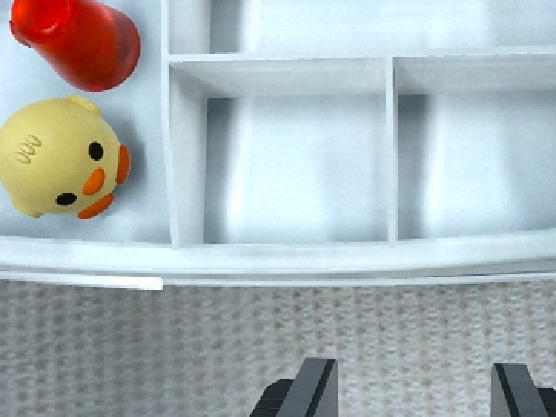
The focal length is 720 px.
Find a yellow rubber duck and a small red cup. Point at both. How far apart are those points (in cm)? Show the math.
Yellow rubber duck: pixel (66, 157), depth ≈ 19.4 cm
Small red cup: pixel (52, 17), depth ≈ 19.4 cm
Gap across the image ≈ 3.8 cm
Depth gap = 19.4 - 19.4 = 0.0 cm
Distance = sqrt(gap across the image^2 + depth gap^2) = sqrt(3.8^2 + 0.0^2) = 3.8 cm
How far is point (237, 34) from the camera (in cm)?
22.5
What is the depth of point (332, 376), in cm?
15.0
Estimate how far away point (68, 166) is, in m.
0.19
